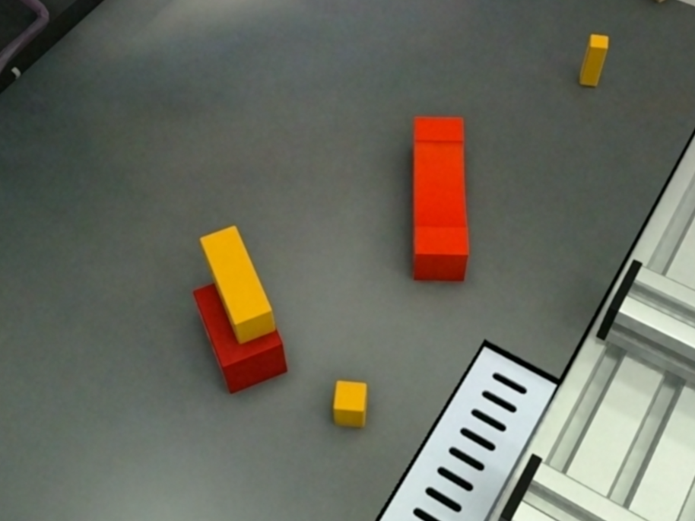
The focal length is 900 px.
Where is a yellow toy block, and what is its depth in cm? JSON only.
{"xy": [233, 258], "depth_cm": 41.3}
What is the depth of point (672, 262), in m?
0.469
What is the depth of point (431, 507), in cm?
40.3
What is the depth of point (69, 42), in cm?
56.9
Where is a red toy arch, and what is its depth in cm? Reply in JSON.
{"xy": [431, 143], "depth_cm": 48.3}
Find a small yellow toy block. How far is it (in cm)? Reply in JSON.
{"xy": [353, 415], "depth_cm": 40.8}
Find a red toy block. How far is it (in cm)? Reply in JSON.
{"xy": [243, 357], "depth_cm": 40.7}
